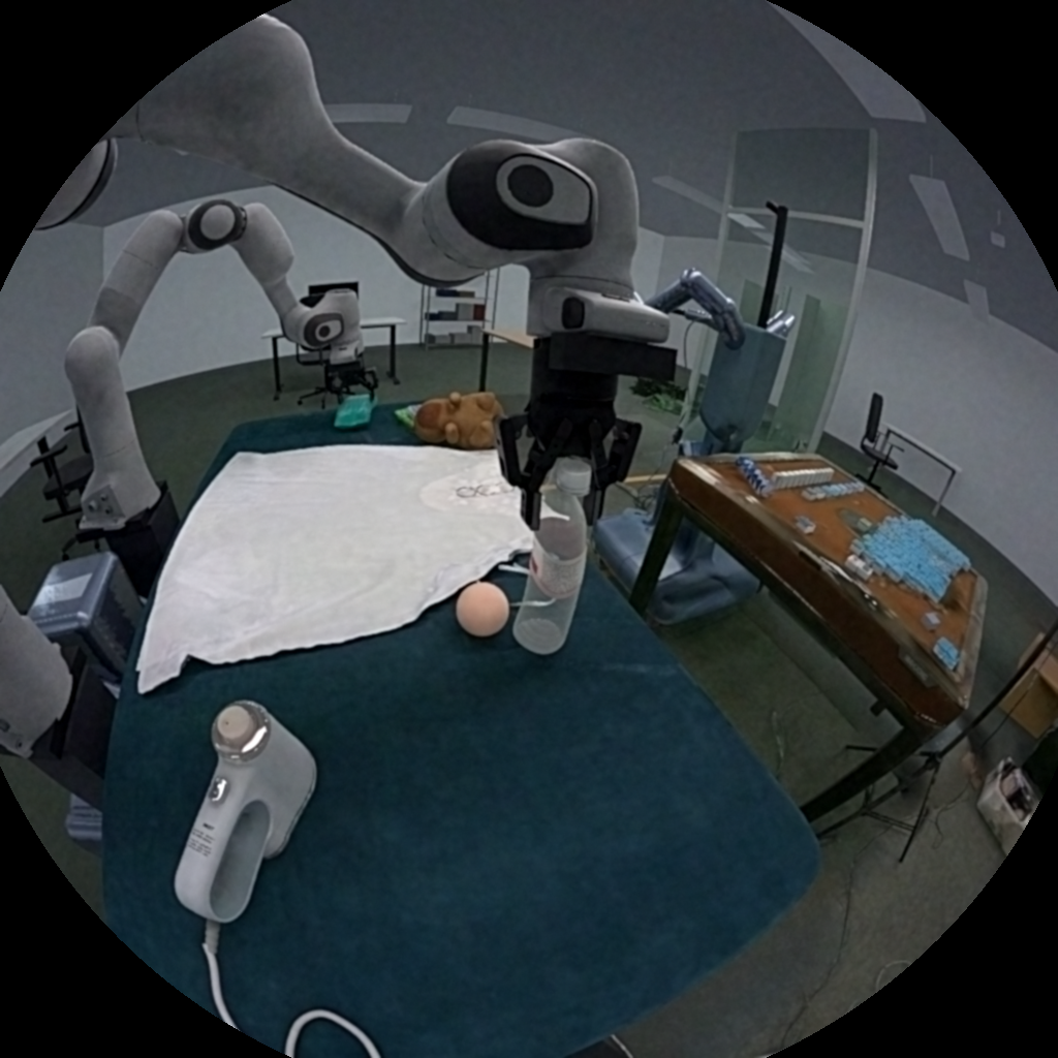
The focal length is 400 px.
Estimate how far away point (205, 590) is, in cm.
44.4
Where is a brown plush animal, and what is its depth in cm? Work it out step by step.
Position in the image: (473, 427)
Edges: (458, 393), (458, 445)
Apparent size = 445 − 393 = 52 px
True size ≈ 12.1 cm
Distance = focal length × true size ÷ apparent size = 400 × 12.1 ÷ 52 = 93.1 cm
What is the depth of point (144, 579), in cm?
58.5
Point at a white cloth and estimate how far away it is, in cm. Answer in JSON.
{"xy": [292, 548], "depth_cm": 55.3}
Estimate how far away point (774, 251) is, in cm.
98.0
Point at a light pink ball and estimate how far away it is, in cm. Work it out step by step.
Position in the image: (490, 609)
Edges: (482, 582), (482, 635)
Apparent size = 635 − 582 = 53 px
True size ≈ 6.1 cm
Distance = focal length × true size ÷ apparent size = 400 × 6.1 ÷ 53 = 46.0 cm
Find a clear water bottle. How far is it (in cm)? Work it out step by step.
Position in the image: (558, 595)
Edges: (531, 556), (584, 567)
Apparent size = √((584 − 531)² + (567 − 556)²) = 54 px
True size ≈ 5.6 cm
Distance = focal length × true size ÷ apparent size = 400 × 5.6 ÷ 54 = 41.5 cm
